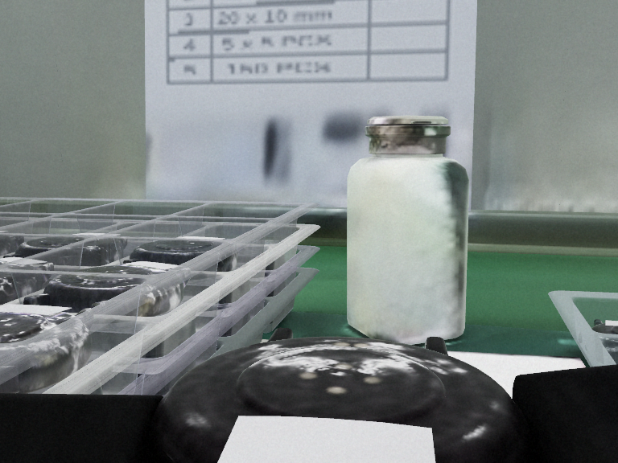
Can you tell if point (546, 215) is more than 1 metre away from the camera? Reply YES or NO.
NO
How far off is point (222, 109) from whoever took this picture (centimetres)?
about 62.7 centimetres
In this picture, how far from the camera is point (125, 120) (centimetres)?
about 68.1 centimetres
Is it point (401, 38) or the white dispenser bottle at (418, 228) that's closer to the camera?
the white dispenser bottle at (418, 228)
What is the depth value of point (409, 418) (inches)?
about 2.8 inches
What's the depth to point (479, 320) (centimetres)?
about 35.8 centimetres
